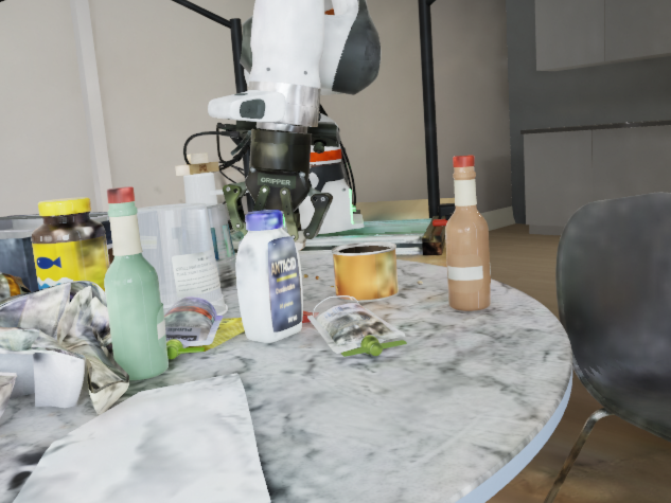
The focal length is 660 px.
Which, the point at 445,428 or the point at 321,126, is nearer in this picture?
the point at 445,428

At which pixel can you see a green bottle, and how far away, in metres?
[140,361], 0.611 metres

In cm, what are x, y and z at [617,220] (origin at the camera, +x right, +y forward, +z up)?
(56.7, 133.4, 6.2)

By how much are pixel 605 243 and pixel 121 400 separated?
1.051m

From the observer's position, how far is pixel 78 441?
0.467 metres

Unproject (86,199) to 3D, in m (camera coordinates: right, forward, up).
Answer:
(-0.283, 0.757, 0.059)

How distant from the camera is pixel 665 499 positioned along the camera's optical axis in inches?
65.67

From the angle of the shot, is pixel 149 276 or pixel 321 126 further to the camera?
pixel 321 126

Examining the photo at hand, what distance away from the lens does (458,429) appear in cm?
46.8

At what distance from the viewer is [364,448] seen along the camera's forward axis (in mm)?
450

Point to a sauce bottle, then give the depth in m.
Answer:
[465,274], 0.753 m

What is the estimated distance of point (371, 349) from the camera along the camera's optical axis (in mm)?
627

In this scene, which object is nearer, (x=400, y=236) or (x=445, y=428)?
(x=445, y=428)

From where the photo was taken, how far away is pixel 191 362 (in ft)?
2.159

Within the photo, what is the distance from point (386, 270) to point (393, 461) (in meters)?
0.431

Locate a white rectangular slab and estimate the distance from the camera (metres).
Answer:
(184, 466), 0.415 metres

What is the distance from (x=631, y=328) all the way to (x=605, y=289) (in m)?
0.105

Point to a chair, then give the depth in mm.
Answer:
(643, 318), 1369 mm

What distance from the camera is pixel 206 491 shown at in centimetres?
38.4

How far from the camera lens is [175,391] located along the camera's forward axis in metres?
0.555

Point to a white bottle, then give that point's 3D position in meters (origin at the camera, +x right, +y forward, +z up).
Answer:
(272, 254), at (-0.065, 0.686, -0.003)

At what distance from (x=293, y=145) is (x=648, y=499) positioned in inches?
56.31
